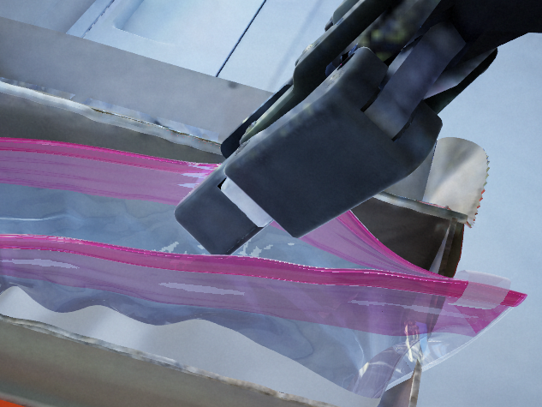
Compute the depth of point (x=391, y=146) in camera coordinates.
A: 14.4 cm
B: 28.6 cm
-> B
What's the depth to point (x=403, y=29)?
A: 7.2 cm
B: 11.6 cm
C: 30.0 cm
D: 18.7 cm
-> C
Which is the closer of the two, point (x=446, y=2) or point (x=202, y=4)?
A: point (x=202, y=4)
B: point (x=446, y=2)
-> B
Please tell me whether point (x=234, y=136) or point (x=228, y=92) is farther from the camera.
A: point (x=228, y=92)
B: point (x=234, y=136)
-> A
